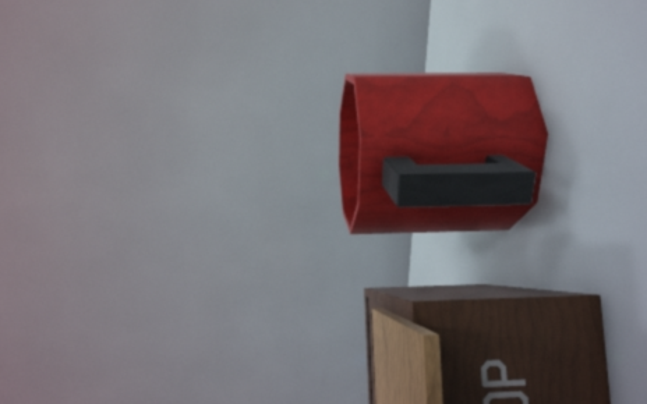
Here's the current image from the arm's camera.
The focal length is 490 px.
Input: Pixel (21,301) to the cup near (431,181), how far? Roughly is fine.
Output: ~50 cm
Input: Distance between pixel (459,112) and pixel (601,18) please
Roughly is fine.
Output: 7 cm
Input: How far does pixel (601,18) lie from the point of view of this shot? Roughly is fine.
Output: The camera is 21 cm from pixel (601,18).
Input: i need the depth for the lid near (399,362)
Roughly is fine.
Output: Somewhere near 21 cm.
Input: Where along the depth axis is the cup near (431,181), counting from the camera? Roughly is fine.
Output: The depth is 22 cm.
